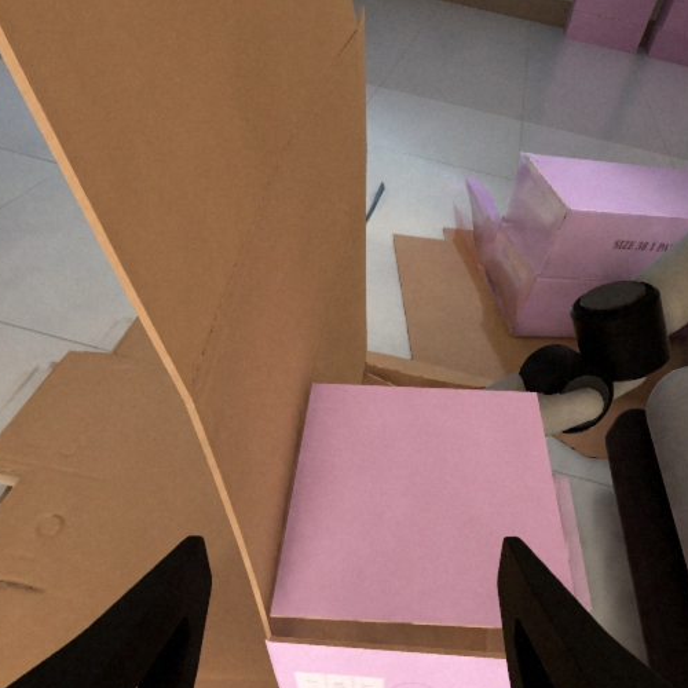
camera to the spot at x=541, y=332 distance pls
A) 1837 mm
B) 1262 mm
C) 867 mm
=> C
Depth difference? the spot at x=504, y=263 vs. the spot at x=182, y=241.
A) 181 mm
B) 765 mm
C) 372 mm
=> B
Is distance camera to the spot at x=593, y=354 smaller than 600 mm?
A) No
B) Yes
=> B
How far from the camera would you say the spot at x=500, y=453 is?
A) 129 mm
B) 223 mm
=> B
